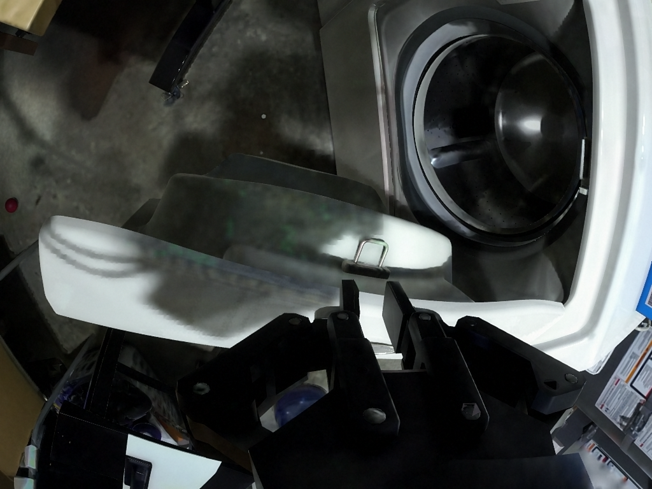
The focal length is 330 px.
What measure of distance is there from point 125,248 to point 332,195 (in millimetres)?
415

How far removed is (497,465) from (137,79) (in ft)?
3.71

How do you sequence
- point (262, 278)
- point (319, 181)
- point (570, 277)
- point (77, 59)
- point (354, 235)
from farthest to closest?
point (77, 59), point (319, 181), point (570, 277), point (354, 235), point (262, 278)

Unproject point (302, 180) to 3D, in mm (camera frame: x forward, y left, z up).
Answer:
(537, 40, 107)

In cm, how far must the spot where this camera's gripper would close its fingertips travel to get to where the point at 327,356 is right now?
5.6

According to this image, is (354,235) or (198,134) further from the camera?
(198,134)

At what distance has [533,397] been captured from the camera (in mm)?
81

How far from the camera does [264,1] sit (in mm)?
826

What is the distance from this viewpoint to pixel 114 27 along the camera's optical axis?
717 mm

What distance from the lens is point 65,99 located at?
74.9cm

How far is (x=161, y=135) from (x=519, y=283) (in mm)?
1027

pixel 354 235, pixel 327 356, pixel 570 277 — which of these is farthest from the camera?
pixel 570 277

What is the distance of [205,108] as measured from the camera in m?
0.91

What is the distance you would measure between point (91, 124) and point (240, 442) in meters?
1.13

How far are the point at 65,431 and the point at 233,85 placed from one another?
1.02 metres

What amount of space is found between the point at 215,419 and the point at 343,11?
34.65 inches

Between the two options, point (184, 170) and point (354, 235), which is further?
point (184, 170)

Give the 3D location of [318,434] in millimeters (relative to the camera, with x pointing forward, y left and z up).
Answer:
(71, 2, -47)

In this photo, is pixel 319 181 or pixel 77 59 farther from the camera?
pixel 77 59

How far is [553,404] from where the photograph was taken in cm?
7.6

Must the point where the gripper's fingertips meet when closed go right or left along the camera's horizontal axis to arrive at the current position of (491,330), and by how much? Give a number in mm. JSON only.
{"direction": "right", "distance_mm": 42}

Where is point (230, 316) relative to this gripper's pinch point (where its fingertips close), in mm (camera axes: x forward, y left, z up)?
(49, 90, -22)

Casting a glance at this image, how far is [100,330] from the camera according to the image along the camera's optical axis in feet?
3.49

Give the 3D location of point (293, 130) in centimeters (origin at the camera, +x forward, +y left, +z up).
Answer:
(101.7, 10.7, 37.0)

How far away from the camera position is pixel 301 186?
1.742 feet

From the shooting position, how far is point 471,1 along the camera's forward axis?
1.256ft

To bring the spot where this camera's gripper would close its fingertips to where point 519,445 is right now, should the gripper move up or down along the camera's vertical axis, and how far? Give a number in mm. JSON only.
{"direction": "down", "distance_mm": 24}
